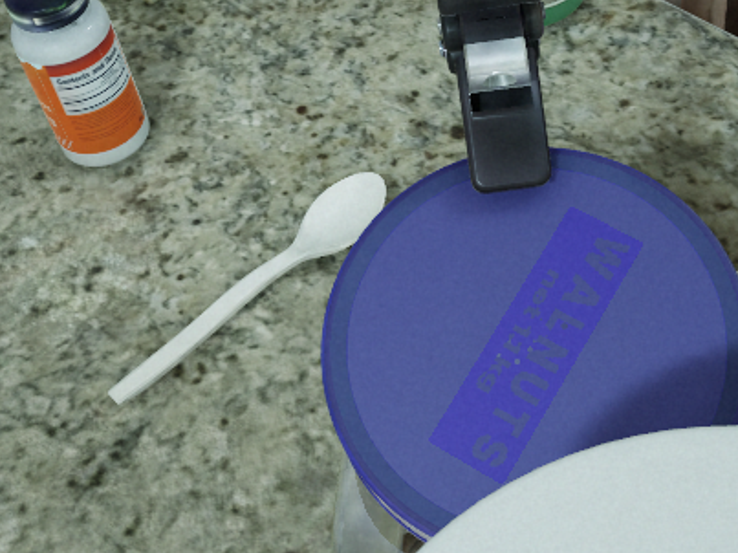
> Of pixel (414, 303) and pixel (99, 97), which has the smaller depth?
Pixel (414, 303)
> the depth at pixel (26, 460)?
Approximately 566 millimetres
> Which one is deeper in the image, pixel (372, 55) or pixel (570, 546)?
Pixel (372, 55)
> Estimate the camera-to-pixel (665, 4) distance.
Approximately 702 millimetres
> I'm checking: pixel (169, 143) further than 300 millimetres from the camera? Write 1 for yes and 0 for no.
1
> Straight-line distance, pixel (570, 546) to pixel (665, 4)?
Approximately 561 millimetres
